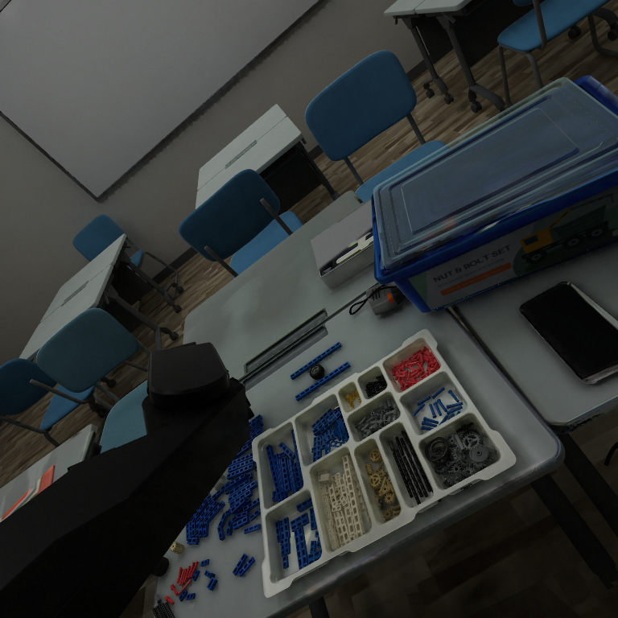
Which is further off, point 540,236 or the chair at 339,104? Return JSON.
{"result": "chair at 339,104"}

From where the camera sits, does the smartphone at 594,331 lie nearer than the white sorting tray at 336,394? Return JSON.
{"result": true}

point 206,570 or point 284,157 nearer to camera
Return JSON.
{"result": "point 206,570"}

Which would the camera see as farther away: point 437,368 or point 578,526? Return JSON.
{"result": "point 578,526"}

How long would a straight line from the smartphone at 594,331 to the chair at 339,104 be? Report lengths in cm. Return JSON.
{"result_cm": 140.6}

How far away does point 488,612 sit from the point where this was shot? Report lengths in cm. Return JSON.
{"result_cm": 95.3}

